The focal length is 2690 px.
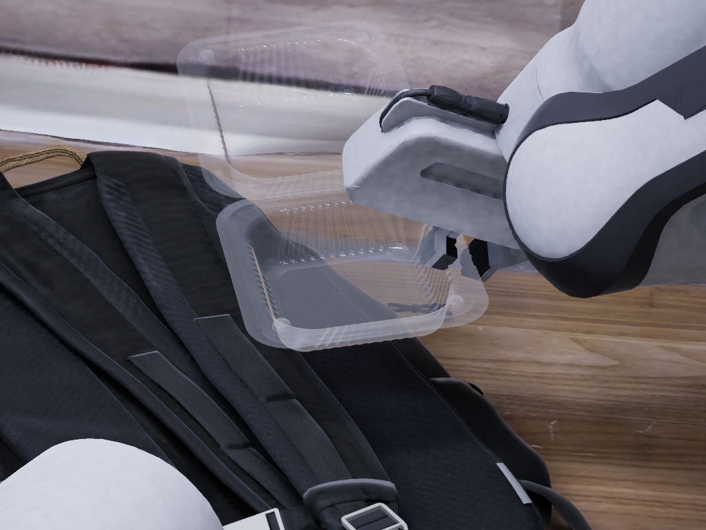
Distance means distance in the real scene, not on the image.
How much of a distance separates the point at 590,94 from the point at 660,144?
0.06 metres

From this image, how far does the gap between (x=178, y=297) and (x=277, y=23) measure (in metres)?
0.30

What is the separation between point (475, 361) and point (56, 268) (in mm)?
272

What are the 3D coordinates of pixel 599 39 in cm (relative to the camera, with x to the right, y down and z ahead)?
(12.7, -11.6, 138.3)

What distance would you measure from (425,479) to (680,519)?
0.16m

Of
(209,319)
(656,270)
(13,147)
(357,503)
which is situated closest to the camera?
(656,270)

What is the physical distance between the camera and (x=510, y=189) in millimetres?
1318

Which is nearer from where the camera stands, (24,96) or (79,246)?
(79,246)

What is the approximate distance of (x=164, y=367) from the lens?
1608mm

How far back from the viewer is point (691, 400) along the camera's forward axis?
66.26 inches

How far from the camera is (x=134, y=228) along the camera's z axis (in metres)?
1.71

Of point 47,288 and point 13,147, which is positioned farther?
point 13,147

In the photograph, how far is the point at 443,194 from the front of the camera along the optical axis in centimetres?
148.0

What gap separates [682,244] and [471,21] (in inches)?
22.38

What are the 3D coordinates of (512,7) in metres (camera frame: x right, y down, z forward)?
(0.108, -0.175, 1.830)

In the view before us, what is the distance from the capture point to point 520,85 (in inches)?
56.93

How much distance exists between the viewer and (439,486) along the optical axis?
1.54 metres

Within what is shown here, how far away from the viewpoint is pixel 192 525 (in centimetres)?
102.9

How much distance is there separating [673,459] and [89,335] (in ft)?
1.19

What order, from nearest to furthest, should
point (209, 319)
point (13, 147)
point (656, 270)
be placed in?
1. point (656, 270)
2. point (209, 319)
3. point (13, 147)

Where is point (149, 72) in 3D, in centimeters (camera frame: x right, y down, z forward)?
(-14.4, -13.6, 190.5)

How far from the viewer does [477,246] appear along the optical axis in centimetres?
155.9

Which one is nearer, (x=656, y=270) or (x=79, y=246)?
(x=656, y=270)
